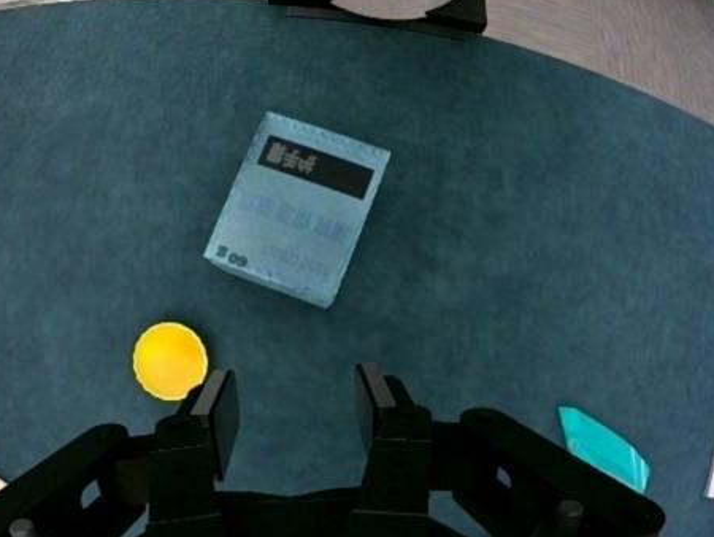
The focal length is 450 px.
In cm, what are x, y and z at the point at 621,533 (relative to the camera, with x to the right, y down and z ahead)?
(4.6, 4.4, 5.9)

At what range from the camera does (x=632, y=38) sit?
4.107 ft

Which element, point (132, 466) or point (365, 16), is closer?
point (132, 466)

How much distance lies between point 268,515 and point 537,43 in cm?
144.6

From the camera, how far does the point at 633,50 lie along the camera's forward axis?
1.245m

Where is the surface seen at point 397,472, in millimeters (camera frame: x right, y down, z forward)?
(8, 37, 76)

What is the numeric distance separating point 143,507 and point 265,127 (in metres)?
0.189

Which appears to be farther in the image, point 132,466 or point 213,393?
point 213,393

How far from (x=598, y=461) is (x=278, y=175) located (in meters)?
0.301

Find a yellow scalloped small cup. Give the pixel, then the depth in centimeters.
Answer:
(173, 370), 27.0 centimeters

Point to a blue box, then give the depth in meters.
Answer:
(286, 226), 0.223 meters

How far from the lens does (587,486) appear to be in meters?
0.073

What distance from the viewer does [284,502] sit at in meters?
0.076

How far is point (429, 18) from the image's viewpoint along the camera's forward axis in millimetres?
315

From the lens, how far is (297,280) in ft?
0.722

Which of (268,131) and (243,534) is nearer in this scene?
(243,534)

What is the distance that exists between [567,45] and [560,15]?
12.4 centimetres

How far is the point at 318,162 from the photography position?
0.228m

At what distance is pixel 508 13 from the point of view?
1.192 m
